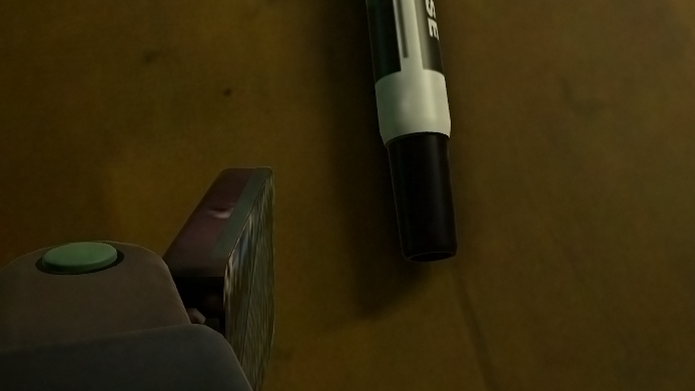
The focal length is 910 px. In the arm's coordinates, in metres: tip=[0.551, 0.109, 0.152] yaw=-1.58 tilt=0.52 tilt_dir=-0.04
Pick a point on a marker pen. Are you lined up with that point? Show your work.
Marker pen: pixel (393, 11)
Going straight down, the gripper lands at: (429, 341)
Offset right in the image: about -0.009 m
Offset up in the image: about 0.076 m
Image right, in the arm's axes = (cos(yaw), sin(yaw)) = (cos(-1.58), sin(-1.58)) = (-0.009, -1.000)
Image up, in the arm's axes = (-sin(yaw), cos(yaw)) = (1.000, -0.009)
Move = offset right * image right + offset up * image up = -0.009 * (-0.009, -1.000) + 0.076 * (1.000, -0.009) = (0.076, 0.008) m
New position = tip + move = (0.551, 0.109) + (0.076, 0.008) = (0.627, 0.117) m
Distance to move = sqrt(0.076^2 + 0.008^2) = 0.076 m
Lined up (within 0.02 m)? 0.076 >= 0.02, so no
